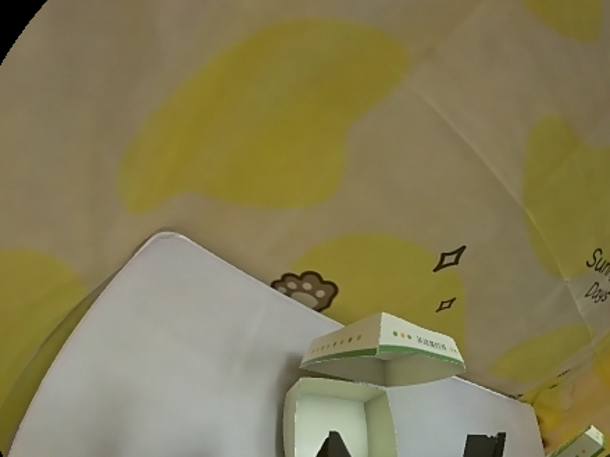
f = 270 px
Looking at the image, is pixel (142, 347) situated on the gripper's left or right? Left.
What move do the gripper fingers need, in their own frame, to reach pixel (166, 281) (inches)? 7.2 inches left; 0.9 inches up; 6.8 inches forward.
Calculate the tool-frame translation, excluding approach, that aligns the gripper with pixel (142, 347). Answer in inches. 7.0 inches left; 1.1 inches down.
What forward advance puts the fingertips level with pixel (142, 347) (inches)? Roughly 4.3 inches.
